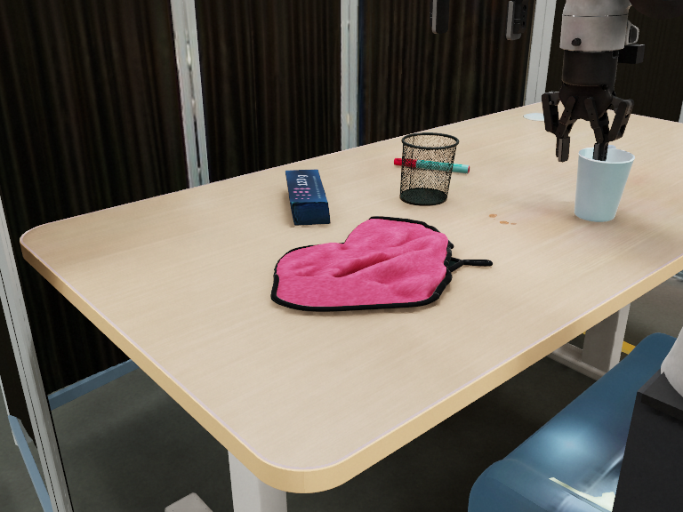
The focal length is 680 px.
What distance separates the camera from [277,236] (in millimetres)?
1002

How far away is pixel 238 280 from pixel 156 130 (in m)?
0.712

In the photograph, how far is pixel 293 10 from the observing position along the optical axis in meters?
1.651

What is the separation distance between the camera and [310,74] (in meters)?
1.753

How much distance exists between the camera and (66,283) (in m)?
0.872

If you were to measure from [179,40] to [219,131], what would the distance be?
229 mm

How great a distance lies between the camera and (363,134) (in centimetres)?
192.5

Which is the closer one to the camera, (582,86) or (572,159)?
(582,86)

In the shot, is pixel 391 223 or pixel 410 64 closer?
pixel 391 223

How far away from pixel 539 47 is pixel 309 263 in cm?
123.8

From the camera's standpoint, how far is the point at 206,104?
5.085 feet

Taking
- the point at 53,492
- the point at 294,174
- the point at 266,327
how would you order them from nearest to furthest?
the point at 266,327 < the point at 53,492 < the point at 294,174

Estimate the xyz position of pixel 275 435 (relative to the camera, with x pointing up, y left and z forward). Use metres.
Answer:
(-0.158, 0.058, 0.602)

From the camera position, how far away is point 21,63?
124.3cm

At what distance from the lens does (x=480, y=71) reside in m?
1.848

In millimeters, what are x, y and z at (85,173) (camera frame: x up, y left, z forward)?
(166, 517, 1387)

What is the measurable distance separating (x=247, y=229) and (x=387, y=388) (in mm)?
443
